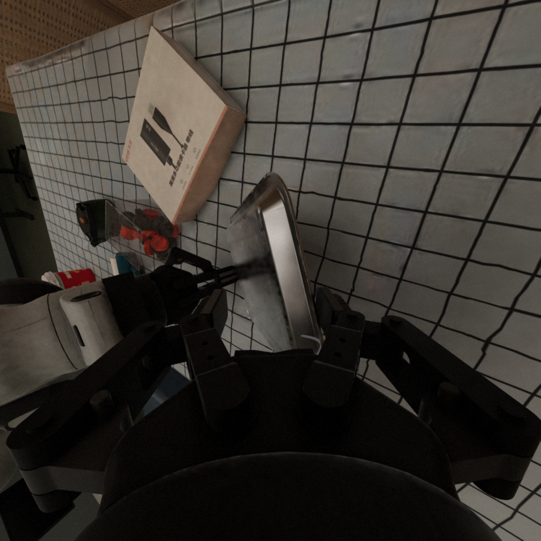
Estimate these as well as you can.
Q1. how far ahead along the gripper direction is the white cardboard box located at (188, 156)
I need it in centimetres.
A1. 20.4

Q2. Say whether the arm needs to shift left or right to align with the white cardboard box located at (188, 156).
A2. left

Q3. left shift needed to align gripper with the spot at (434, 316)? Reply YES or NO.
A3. NO

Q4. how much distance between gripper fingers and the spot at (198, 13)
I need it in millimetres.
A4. 395

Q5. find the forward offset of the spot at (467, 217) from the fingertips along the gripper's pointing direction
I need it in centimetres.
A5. 7.5

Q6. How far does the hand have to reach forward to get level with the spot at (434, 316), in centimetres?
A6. 7.9

